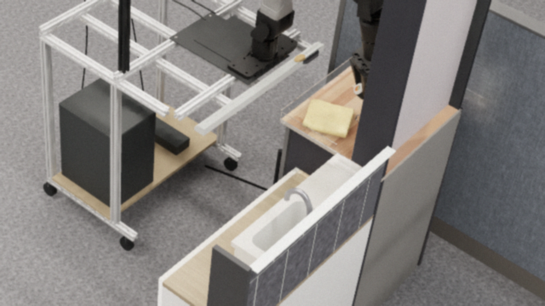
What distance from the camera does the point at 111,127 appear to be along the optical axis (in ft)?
8.79

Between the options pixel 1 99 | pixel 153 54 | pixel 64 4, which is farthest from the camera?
pixel 64 4

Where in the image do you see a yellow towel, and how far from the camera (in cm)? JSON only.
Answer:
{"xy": [323, 112], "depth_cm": 250.7}

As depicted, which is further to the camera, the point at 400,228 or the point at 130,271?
the point at 130,271

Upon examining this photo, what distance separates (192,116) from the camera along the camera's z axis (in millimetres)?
3379

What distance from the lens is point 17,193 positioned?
10.026 ft

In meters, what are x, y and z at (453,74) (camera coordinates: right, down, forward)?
(0.421, -0.183, 2.509)

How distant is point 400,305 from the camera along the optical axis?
2896mm

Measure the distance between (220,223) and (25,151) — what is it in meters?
0.63

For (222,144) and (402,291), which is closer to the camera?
(402,291)

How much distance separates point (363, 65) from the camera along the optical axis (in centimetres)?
242.1

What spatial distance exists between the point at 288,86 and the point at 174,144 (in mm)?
592

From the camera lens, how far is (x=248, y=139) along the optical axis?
3324 mm

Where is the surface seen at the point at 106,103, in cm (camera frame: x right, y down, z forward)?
(-44.0, -13.2, 284.7)

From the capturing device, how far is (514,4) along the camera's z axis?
4.03 m

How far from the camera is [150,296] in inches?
111.49

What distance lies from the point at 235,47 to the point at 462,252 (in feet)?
3.03

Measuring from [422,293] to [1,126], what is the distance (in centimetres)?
135.2
